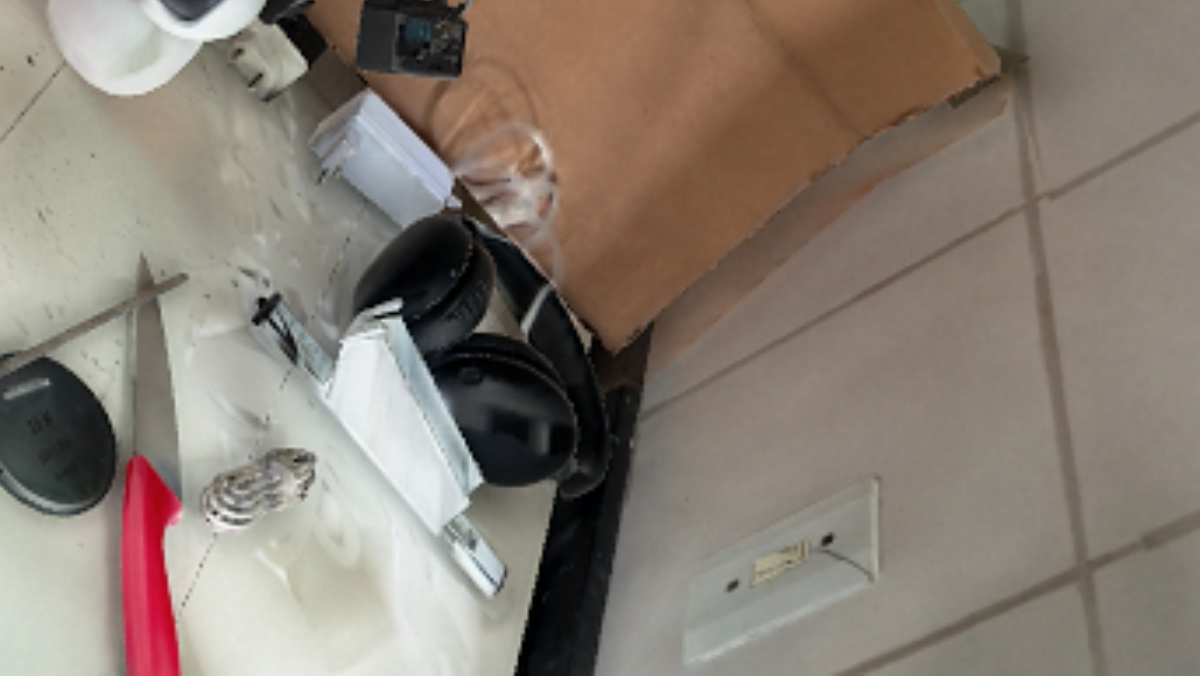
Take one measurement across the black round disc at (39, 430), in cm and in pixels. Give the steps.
True size ≈ 7.4 cm
Edges: (9, 375), (85, 511)
Size in pixels = √((85 - 9)² + (511 - 375)²) = 156 px
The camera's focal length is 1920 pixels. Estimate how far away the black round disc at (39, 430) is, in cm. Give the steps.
Depth = focal length · true size / size in pixels = 1920 · 7.4 / 156 = 91.1 cm
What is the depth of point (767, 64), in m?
1.29
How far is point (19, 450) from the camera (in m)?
0.90
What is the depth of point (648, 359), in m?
1.39
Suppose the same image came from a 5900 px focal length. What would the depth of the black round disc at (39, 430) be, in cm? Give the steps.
Depth = focal length · true size / size in pixels = 5900 · 7.4 / 156 = 279.9 cm
